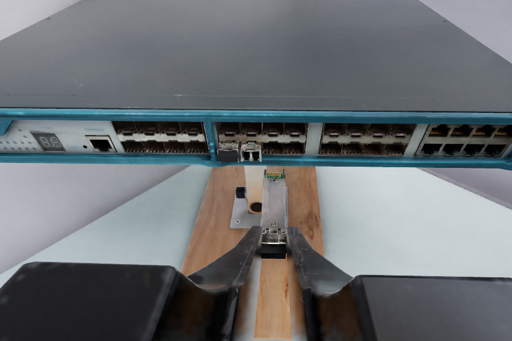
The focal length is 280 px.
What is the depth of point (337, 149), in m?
0.19
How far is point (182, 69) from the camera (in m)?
0.21
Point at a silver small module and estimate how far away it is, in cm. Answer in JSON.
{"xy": [276, 193], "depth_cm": 15.8}
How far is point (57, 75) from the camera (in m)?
0.20
